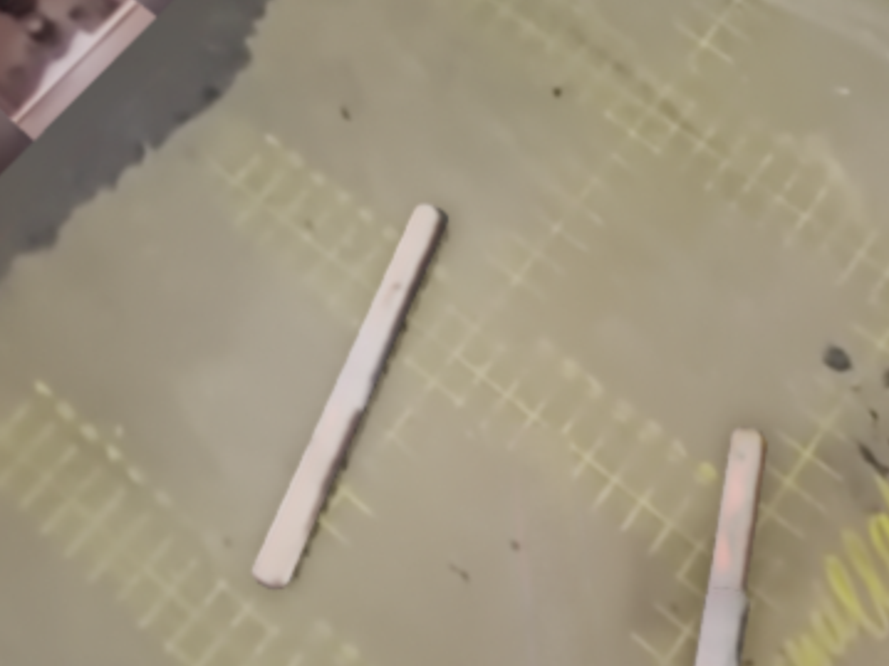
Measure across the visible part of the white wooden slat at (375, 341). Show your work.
Actual size ≈ 12.3 cm
Endpoints: (265, 586), (436, 208)
Size in the image = √((436 − 265)² + (586 − 208)²) = 415 px
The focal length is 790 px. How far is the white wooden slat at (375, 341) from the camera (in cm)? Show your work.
Distance = focal length × actual size / size in the image = 790 × 12.3 / 415 = 23.4 cm
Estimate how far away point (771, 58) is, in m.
0.27
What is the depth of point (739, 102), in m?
0.27
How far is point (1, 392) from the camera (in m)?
0.25
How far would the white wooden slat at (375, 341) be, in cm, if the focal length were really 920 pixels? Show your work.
Distance = focal length × actual size / size in the image = 920 × 12.3 / 415 = 27.3 cm
